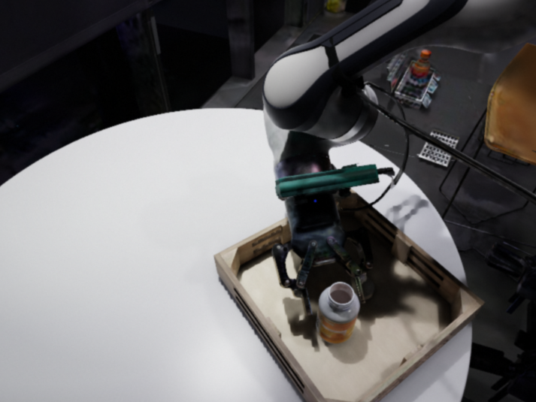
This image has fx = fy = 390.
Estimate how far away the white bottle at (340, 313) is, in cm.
52.6
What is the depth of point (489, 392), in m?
1.54
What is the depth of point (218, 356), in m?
0.56
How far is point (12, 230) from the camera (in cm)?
70.9
